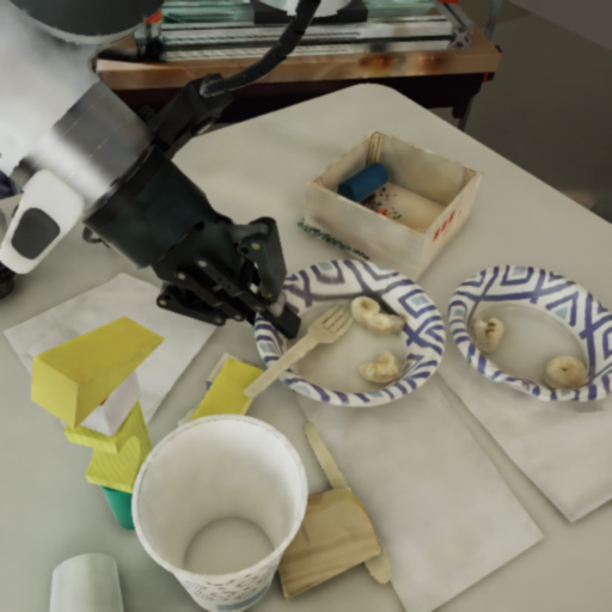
viewer distance to the yellow block at x=73, y=386 (cm): 26.1
distance camera to the surface at x=606, y=380 (cm): 45.6
point-to-point distance the wooden box at x=441, y=189–the yellow block at x=73, y=386 (cm): 47.9
